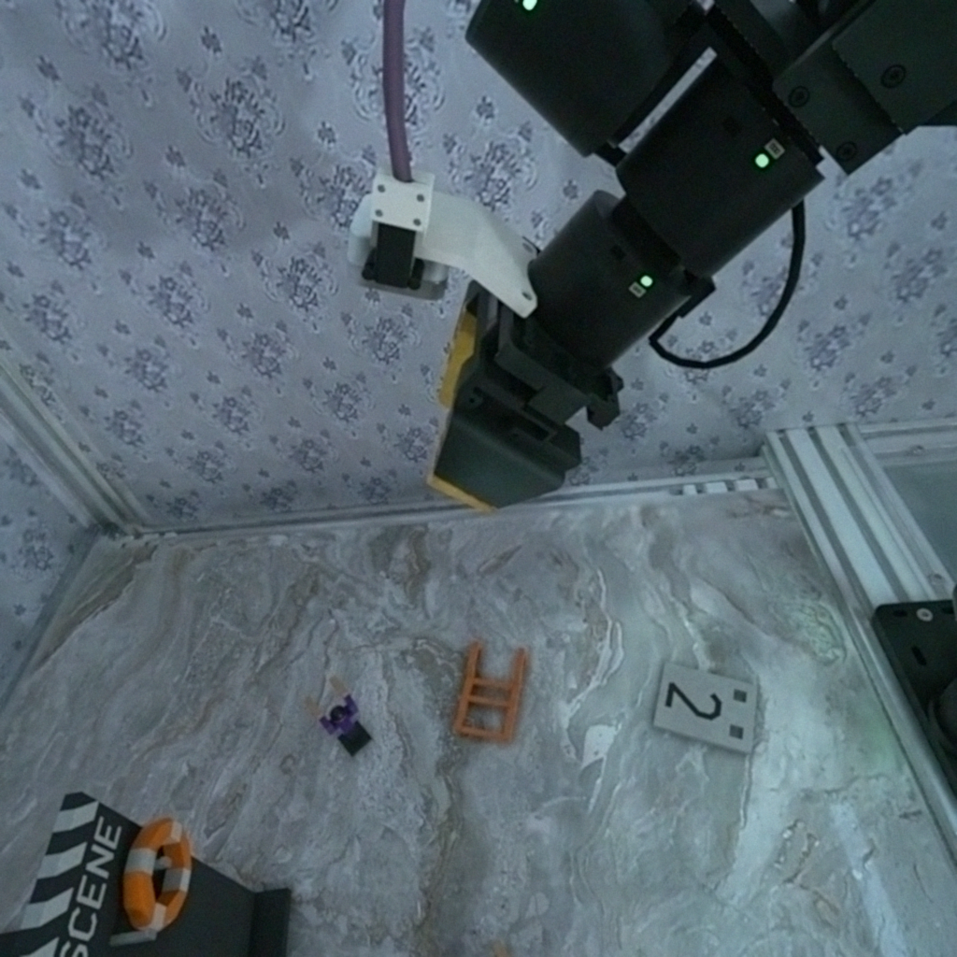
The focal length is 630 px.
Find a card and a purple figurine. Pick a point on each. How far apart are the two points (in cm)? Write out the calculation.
Card: at (693, 704), depth ≈ 46.8 cm
Purple figurine: at (353, 740), depth ≈ 48.1 cm
Gap in the image plane ≈ 25.6 cm
Depth gap = 48.1 - 46.8 = 1.3 cm
Straight-line distance = sqrt(gap in the image plane^2 + depth gap^2) = sqrt(25.6^2 + 1.3^2) = 25.6 cm
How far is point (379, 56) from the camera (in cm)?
42.4
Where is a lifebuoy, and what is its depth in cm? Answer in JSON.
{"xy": [147, 907], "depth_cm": 28.8}
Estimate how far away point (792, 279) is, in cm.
23.4
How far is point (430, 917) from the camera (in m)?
0.403
